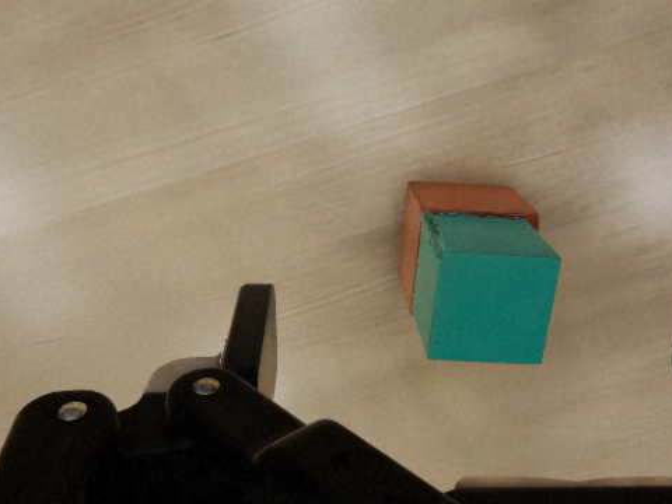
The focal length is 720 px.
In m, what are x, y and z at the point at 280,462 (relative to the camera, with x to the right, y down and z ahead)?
(-0.007, 0.025, 0.086)

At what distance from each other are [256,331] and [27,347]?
11.37 inches

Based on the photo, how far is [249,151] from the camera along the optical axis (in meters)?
0.344

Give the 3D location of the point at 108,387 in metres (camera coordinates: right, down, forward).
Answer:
(-0.122, 0.072, 0.383)

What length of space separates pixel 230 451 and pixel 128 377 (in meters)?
0.306

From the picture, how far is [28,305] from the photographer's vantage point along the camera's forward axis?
14.41 inches

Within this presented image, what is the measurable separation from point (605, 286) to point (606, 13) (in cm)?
13.4

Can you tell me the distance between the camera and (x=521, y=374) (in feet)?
1.283

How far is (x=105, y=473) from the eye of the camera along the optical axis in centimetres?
10.0

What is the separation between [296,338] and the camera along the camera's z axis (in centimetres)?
37.8

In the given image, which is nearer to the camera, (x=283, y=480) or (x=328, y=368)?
(x=283, y=480)

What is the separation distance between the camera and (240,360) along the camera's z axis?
119 mm

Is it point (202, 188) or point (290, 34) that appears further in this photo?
point (202, 188)

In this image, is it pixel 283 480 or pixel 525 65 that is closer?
pixel 283 480

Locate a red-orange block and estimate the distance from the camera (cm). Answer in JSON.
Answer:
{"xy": [441, 193], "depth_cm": 33.0}

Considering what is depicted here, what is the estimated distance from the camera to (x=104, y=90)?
33.1cm

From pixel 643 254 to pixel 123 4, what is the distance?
0.277 metres

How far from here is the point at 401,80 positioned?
0.336m

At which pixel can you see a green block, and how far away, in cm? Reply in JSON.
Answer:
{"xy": [482, 314], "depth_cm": 27.2}
